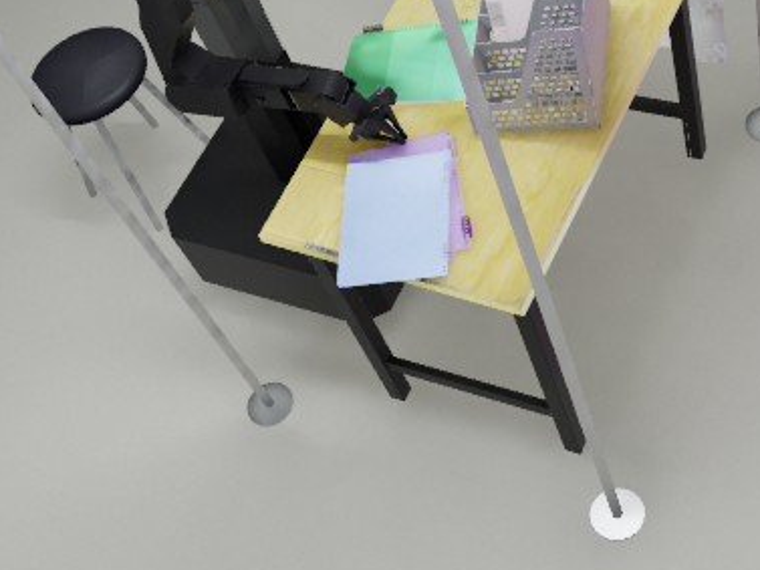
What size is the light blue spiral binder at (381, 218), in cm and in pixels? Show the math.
Actual size ≈ 21.4 cm
Edge pixels: (342, 217), (449, 220)
Size in pixels = √((449 - 342)² + (220 - 217)²) = 107 px
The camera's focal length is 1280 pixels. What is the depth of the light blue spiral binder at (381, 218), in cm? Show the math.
Depth = focal length · actual size / size in pixels = 1280 · 21.4 / 107 = 256.0 cm
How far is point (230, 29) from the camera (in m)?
2.79
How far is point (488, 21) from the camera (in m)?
2.60
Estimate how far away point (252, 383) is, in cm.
306.9
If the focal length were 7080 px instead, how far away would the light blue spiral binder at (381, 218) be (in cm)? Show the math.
Depth = focal length · actual size / size in pixels = 7080 · 21.4 / 107 = 1416.0 cm
